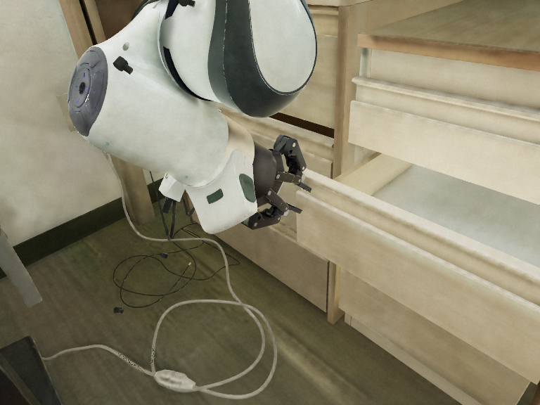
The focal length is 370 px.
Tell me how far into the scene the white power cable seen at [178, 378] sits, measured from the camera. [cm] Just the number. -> 83.6
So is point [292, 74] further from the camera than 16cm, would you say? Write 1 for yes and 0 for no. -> 1
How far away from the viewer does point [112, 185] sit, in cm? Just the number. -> 132.5
